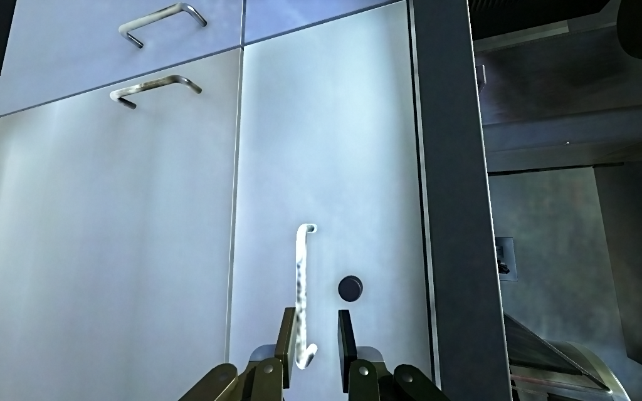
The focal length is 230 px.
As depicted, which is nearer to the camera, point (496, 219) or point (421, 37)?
point (421, 37)

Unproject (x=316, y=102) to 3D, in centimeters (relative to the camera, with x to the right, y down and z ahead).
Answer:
(-0.4, -9.1, 21.1)

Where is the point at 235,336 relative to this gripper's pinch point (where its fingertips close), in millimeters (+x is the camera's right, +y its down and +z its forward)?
(-74, 45, 57)

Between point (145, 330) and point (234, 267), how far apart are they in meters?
0.125

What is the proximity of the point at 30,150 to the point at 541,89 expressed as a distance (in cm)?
81.8

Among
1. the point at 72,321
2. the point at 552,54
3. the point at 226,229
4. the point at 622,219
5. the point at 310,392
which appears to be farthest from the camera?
the point at 622,219

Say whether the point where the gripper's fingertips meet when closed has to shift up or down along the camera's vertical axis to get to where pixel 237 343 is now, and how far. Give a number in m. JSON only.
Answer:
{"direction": "down", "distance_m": 0.050}

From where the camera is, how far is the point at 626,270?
21.31 inches

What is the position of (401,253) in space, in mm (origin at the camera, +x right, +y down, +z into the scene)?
(61, 40, 172)

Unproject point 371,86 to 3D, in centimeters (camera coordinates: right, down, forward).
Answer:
(4.4, -9.9, 19.7)

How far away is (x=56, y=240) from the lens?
29.7cm

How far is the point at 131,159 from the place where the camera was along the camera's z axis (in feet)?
0.904

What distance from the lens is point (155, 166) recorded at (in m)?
0.262

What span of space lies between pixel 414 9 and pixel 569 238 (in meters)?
0.780

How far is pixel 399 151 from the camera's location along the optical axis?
0.183 m

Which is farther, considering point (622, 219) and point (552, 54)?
point (622, 219)

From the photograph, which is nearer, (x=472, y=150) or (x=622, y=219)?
(x=472, y=150)

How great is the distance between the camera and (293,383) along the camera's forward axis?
0.183m

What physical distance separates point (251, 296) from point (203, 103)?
0.211 meters

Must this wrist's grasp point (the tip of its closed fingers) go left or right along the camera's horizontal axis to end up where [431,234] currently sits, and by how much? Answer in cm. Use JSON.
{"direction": "right", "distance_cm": 7.9}

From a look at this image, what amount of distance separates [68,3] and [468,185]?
0.641 m

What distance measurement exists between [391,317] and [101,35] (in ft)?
1.710

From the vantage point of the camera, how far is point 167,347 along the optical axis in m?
0.223

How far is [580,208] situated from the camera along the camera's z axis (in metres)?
0.615

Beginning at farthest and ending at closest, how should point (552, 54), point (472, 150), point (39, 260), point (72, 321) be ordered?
point (552, 54), point (39, 260), point (72, 321), point (472, 150)

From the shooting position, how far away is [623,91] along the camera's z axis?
34.4 centimetres

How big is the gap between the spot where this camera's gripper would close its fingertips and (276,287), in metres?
0.063
